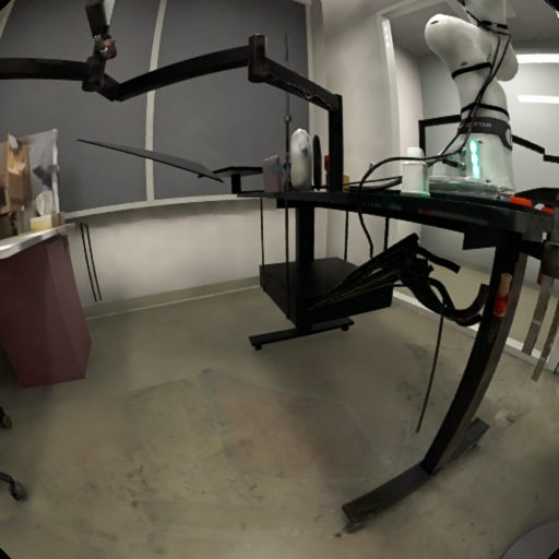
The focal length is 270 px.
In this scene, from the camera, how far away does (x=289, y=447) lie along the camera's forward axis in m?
0.790

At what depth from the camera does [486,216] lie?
7.41 inches

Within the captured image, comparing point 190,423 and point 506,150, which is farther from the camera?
point 190,423

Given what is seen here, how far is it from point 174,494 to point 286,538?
35.6cm

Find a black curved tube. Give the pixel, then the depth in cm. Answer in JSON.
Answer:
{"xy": [478, 301], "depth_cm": 34.4}

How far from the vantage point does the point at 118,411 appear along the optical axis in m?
0.878

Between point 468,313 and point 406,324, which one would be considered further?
point 406,324

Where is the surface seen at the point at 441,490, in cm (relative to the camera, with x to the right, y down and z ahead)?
(50.4, 65.6, 53.5)

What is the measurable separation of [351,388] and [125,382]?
3.431 ft

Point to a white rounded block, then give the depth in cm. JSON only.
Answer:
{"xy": [302, 168], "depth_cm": 55.3}

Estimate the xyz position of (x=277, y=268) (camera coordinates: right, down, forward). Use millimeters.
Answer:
(-8, -53, 1238)

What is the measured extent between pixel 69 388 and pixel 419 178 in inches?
60.20

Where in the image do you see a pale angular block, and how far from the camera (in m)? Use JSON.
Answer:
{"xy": [272, 185], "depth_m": 0.668}

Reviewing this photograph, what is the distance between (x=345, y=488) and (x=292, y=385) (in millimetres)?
538

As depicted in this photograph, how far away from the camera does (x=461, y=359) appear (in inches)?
46.47

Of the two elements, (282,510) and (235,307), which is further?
(235,307)

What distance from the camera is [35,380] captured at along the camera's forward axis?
87.5 centimetres

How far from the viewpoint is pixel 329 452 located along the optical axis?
760mm

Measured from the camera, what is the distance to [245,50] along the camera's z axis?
0.783ft

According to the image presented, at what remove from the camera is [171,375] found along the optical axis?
45.26 inches
